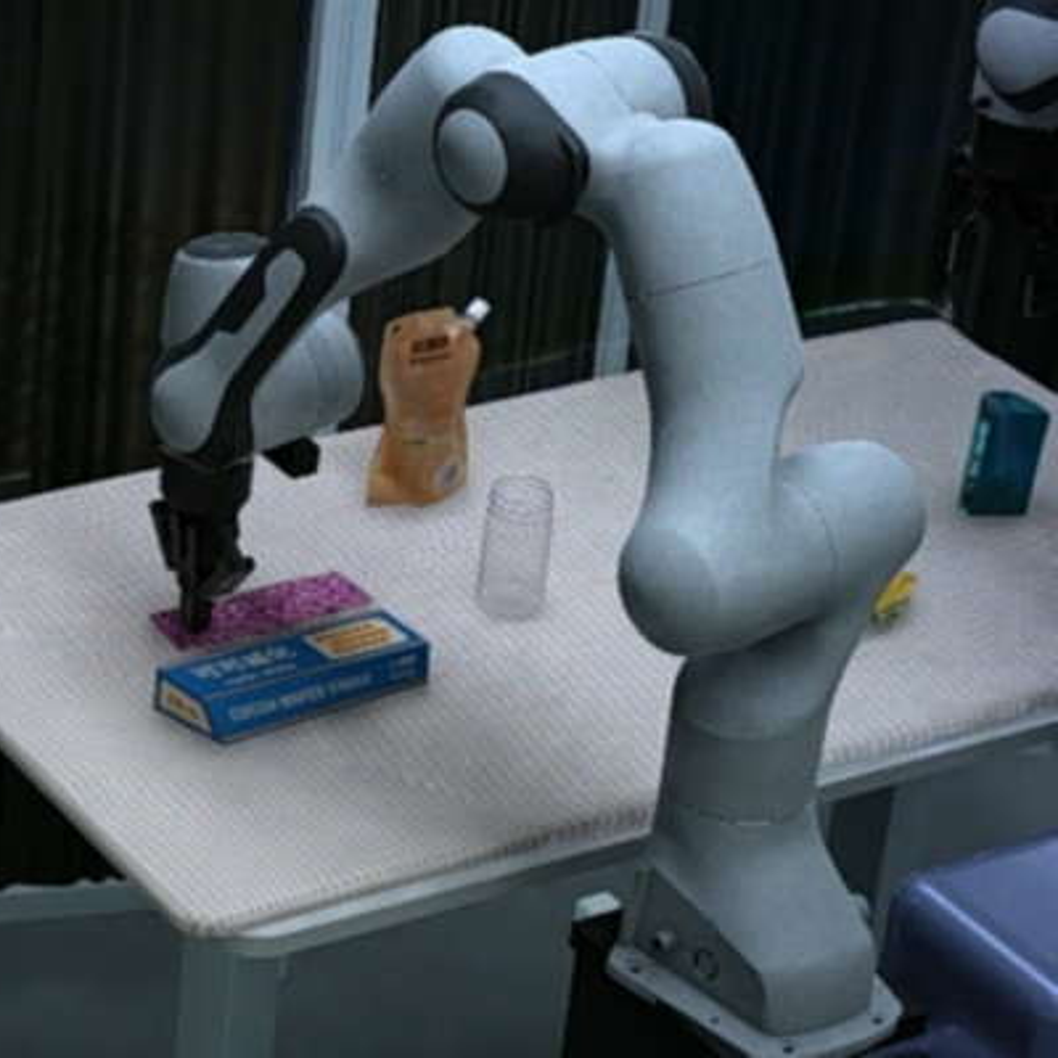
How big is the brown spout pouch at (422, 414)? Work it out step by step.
Real size ~ 18.1 cm
Edges: (414, 507), (432, 310)
Size in the image = sqrt((432 - 414)**2 + (507 - 310)**2) = 198 px
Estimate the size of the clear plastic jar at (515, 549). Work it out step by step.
Real size ~ 11.6 cm
Edges: (508, 616), (524, 478)
Size in the image = sqrt((524 - 508)**2 + (616 - 478)**2) = 139 px
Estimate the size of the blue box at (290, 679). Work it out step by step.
Real size ~ 22.9 cm
Edges: (162, 714), (431, 643)
Size in the image = sqrt((431 - 162)**2 + (714 - 643)**2) = 278 px
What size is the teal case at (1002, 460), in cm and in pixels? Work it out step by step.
Real size ~ 11.1 cm
Edges: (989, 515), (1019, 394)
Size in the image = sqrt((1019 - 989)**2 + (515 - 394)**2) = 125 px
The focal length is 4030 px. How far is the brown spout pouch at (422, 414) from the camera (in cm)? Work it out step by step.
Depth = focal length * real size / size in the image = 4030 * 18.1 / 198 = 368.4 cm
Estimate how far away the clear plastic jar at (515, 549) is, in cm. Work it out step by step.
Depth = focal length * real size / size in the image = 4030 * 11.6 / 139 = 336.3 cm
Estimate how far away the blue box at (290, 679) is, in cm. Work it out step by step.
Depth = focal length * real size / size in the image = 4030 * 22.9 / 278 = 332.0 cm
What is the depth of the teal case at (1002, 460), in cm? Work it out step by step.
Depth = focal length * real size / size in the image = 4030 * 11.1 / 125 = 357.9 cm
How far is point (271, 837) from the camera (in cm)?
305.5
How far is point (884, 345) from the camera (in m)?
3.88
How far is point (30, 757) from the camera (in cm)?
313.4
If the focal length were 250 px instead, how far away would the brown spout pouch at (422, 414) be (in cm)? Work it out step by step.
Depth = focal length * real size / size in the image = 250 * 18.1 / 198 = 22.9 cm
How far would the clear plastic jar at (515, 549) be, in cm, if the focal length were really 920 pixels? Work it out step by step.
Depth = focal length * real size / size in the image = 920 * 11.6 / 139 = 76.8 cm
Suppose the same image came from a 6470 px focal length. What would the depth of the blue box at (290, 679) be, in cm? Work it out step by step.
Depth = focal length * real size / size in the image = 6470 * 22.9 / 278 = 533.0 cm
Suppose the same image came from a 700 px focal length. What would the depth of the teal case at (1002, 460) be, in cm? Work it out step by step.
Depth = focal length * real size / size in the image = 700 * 11.1 / 125 = 62.2 cm
